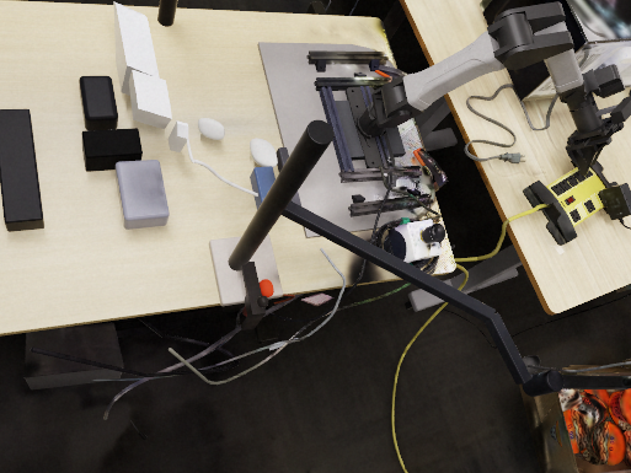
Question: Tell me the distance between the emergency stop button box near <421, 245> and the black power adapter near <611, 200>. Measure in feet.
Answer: 2

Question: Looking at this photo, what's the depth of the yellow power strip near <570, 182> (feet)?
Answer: 5

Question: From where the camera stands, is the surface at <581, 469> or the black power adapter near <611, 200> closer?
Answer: black power adapter near <611, 200>

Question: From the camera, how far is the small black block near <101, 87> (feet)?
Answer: 4

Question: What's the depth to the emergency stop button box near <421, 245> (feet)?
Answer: 4

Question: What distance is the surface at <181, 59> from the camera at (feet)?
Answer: 4

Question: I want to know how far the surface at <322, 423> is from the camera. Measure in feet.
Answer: 7

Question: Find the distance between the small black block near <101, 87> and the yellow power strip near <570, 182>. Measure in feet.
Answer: 4

